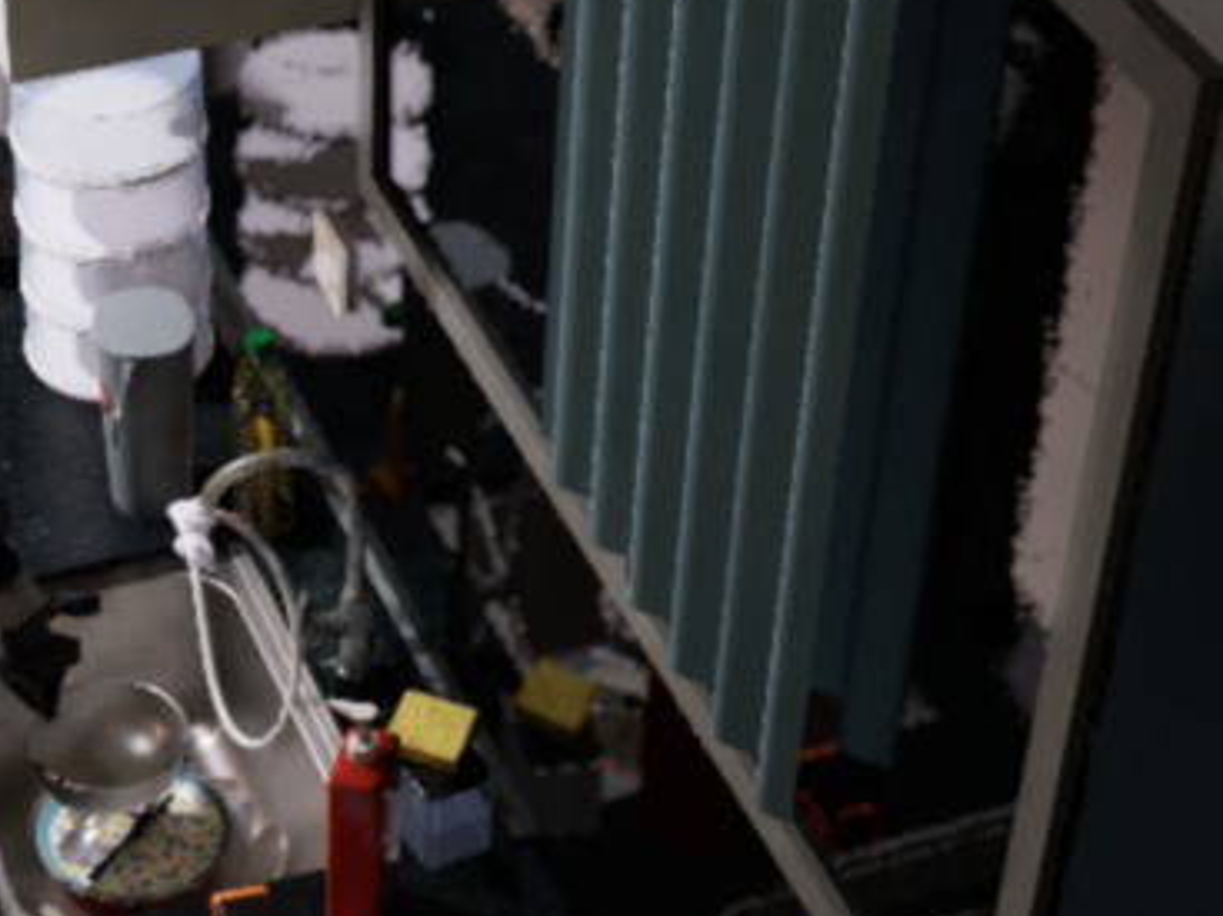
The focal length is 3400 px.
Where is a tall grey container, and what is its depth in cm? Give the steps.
Pixel: (154, 401)
Endpoints: (144, 287), (144, 519)
Apparent span = 519 − 287 = 232 px
Actual span ≈ 27.5 cm
Depth = focal length × actual span / apparent span = 3400 × 27.5 / 232 = 403.0 cm
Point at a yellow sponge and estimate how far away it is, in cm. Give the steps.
Pixel: (451, 724)
Endpoints: (393, 719), (472, 746)
Apparent span = √((472 − 393)² + (746 − 719)²) = 83 px
Actual span ≈ 9.0 cm
Depth = focal length × actual span / apparent span = 3400 × 9.0 / 83 = 368.7 cm
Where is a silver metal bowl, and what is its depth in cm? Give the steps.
Pixel: (114, 737)
Endpoints: (27, 747), (186, 747)
Apparent span = 186 − 27 = 159 px
Actual span ≈ 17.8 cm
Depth = focal length × actual span / apparent span = 3400 × 17.8 / 159 = 380.6 cm
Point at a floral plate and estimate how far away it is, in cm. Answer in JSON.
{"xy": [174, 851], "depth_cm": 387.9}
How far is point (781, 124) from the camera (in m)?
2.35
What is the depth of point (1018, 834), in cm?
234.2
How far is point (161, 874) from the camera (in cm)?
385.1
